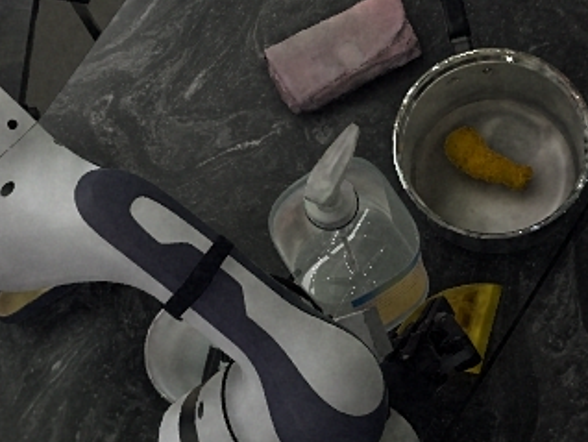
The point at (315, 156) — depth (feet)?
5 feet from the camera.
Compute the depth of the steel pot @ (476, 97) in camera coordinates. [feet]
Roughly 5 feet from the viewpoint.
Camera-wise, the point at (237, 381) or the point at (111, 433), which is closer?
Should be the point at (237, 381).
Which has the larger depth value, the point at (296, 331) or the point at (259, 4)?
My answer is the point at (259, 4).
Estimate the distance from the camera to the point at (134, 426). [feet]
Somewhere near 5 feet.
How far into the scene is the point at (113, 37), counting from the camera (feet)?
5 feet.
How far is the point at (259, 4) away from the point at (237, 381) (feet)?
I'd say 2 feet.
